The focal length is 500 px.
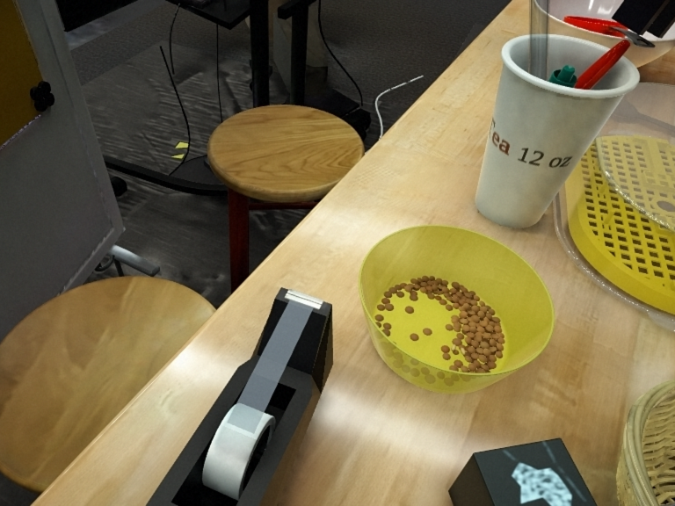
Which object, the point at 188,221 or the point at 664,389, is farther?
the point at 188,221

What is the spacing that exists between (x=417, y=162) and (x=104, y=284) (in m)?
0.53

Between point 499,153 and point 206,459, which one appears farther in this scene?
point 499,153

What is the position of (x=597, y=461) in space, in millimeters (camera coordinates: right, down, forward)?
(149, 120, 297)

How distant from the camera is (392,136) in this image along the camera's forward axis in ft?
1.71

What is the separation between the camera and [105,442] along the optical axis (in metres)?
0.28

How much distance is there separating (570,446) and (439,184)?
248mm

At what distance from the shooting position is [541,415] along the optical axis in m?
0.31

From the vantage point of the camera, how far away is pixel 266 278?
37.3 cm

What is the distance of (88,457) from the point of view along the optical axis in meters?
0.27

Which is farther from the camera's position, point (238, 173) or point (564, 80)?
point (238, 173)

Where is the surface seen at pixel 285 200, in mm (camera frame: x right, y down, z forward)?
(-99, -99, 941)

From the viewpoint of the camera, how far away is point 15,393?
2.031 feet

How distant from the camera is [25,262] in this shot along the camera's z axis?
1048mm

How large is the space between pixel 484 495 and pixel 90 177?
3.991 feet

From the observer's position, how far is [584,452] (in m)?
0.30
